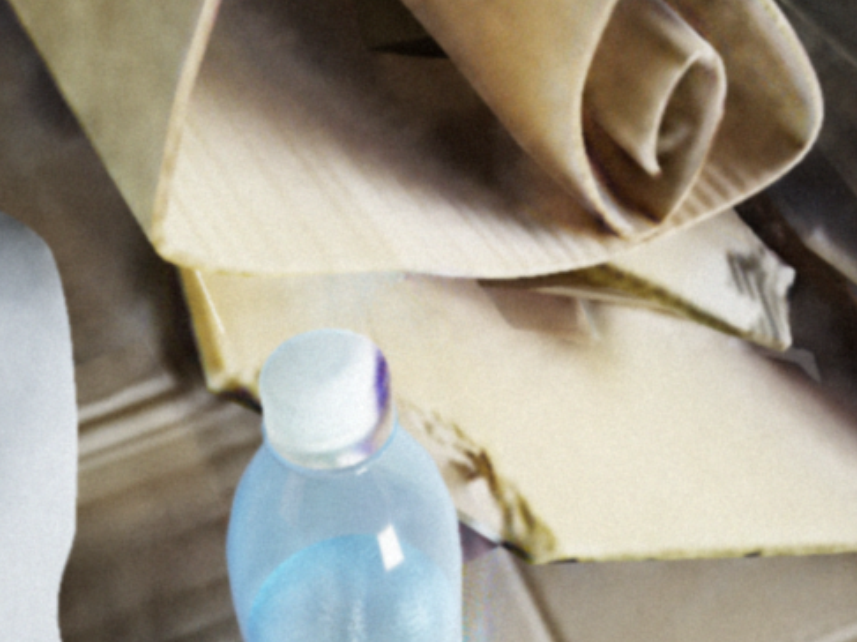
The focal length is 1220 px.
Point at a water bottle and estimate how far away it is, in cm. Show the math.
Location: (369, 565)
Edge pixels: (225, 556), (461, 556)
Size in the image = 461 - 225 = 236 px
True size: about 6.2 cm
Distance = focal length * true size / size in the image = 1220 * 6.2 / 236 = 32.1 cm
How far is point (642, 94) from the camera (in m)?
0.320
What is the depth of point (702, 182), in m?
0.374
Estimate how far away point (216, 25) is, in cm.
35.1
